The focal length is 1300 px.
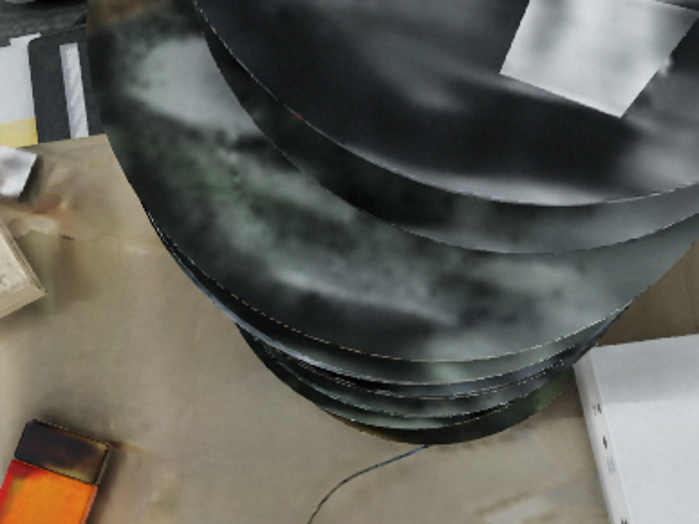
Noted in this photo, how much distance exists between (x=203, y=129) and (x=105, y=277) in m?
0.354

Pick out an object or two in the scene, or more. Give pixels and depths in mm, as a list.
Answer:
- white box [685,510]: 635 mm

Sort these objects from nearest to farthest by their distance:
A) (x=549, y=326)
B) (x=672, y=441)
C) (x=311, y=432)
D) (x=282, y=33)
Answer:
(x=282, y=33) < (x=549, y=326) < (x=672, y=441) < (x=311, y=432)

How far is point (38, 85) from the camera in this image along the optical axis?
42.37 inches

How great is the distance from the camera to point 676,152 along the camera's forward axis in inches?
11.77

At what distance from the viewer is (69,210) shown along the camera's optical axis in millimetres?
717

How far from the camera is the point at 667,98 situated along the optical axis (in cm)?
30.1

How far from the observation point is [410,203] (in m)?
0.362

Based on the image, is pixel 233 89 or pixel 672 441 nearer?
pixel 233 89

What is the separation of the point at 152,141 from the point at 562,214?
4.63 inches

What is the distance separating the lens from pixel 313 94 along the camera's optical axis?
0.988 feet

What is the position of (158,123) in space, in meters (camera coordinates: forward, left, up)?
(0.371, 0.055, 0.039)

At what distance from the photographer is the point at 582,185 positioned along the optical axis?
0.298 metres

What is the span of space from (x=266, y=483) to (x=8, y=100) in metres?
0.529

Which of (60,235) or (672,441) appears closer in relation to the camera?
(672,441)

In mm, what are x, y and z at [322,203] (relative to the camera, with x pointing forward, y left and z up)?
(367, 8, 17)

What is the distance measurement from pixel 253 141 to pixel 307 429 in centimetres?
34.7

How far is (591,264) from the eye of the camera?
0.364m
